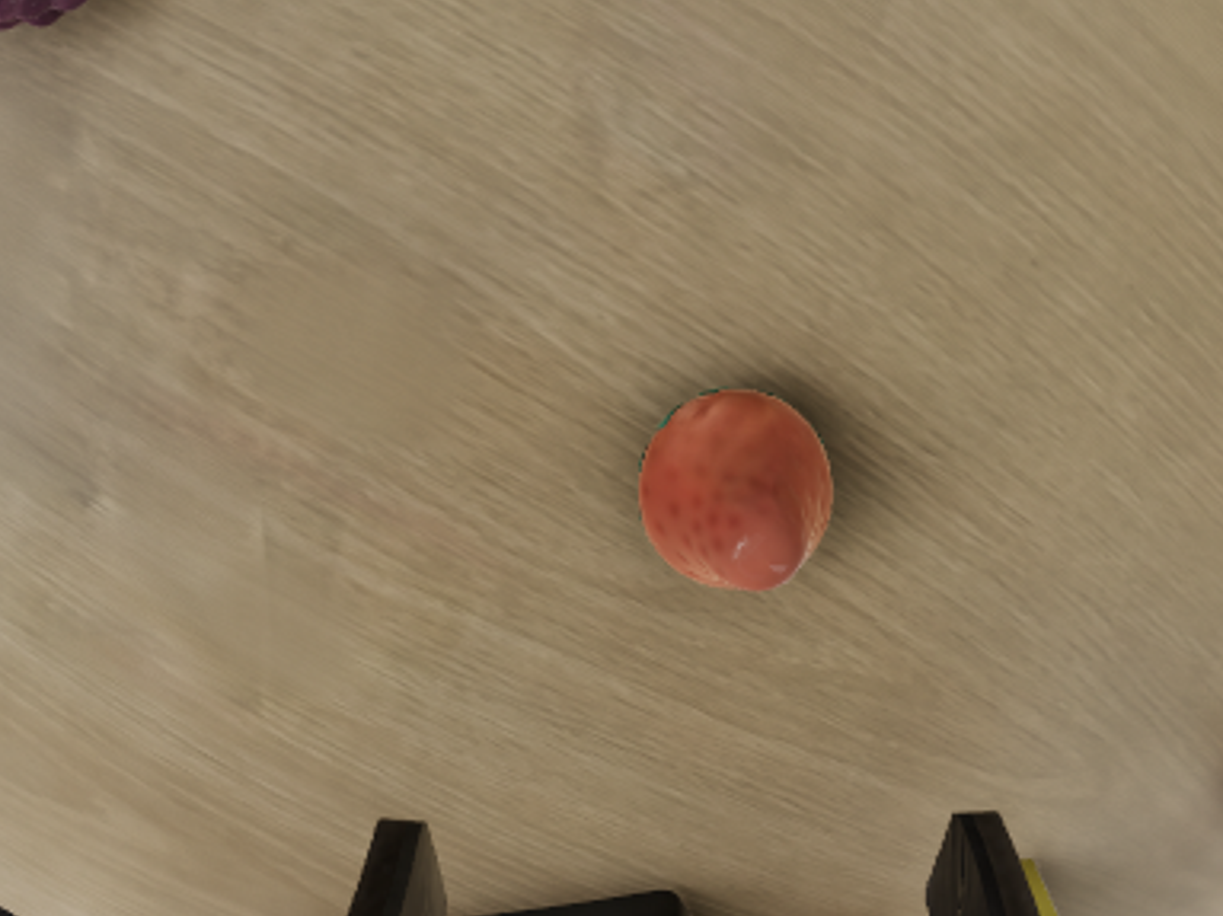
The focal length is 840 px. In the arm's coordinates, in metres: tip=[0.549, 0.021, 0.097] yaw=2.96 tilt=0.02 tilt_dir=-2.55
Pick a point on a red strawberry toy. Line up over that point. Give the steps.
Red strawberry toy: pixel (732, 467)
Spot straight below the gripper: (665, 539)
Error right in the image ~ 0.012 m
Error up in the image ~ 0.034 m
Image right, in the arm's axes = (cos(yaw), sin(yaw)) = (cos(2.96), sin(2.96)) = (-0.984, 0.181)
Image up, in the arm's axes = (-sin(yaw), cos(yaw)) = (-0.181, -0.984)
Move = error right * image right + error up * image up = 0.012 * (-0.984, 0.181) + 0.034 * (-0.181, -0.984) = (-0.018, -0.031) m
Goal = tip + move = (0.549, 0.021) + (-0.018, -0.031) = (0.531, -0.010) m
Distance to move = sqrt((-0.018)**2 + (-0.031)**2) = 0.036 m
Lined up to begin with (within 0.02 m)? 0.036 >= 0.02, so no
